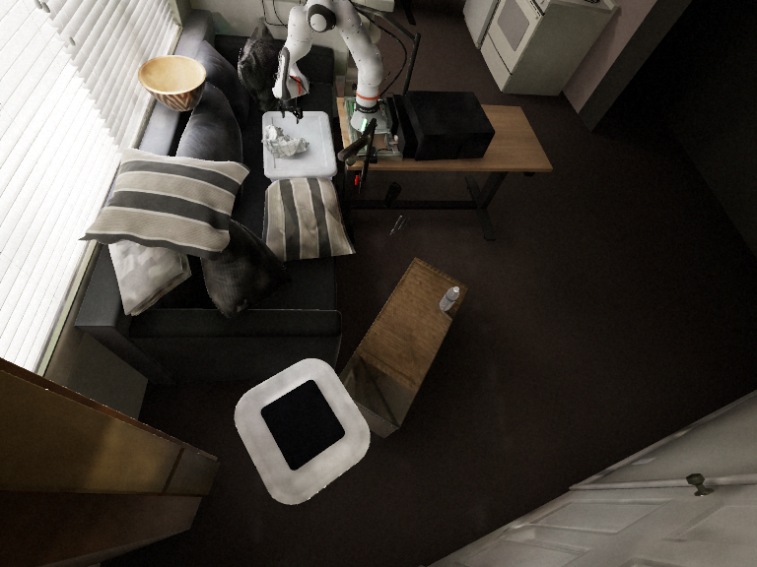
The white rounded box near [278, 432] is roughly 37 cm across.
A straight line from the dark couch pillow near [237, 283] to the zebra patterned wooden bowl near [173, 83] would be 126 cm long.
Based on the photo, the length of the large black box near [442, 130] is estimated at 56 cm.
